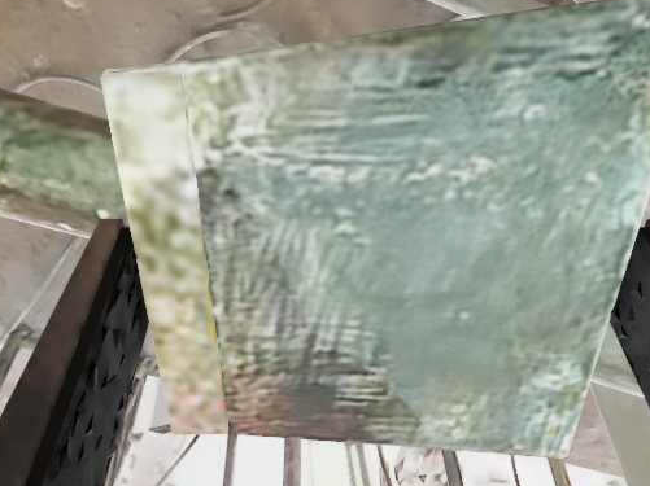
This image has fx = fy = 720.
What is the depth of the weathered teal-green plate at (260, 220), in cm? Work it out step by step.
Real size ≈ 8.8 cm
Opposite edges: (142, 290), (642, 220)
Size in the image = sqrt((642 - 142)^2 + (290 - 220)^2) = 505 px
Depth = focal length * real size / size in the image = 720 * 8.8 / 505 = 12.5 cm
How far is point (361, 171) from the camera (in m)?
0.117
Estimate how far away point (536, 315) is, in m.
0.136
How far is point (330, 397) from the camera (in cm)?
14.9
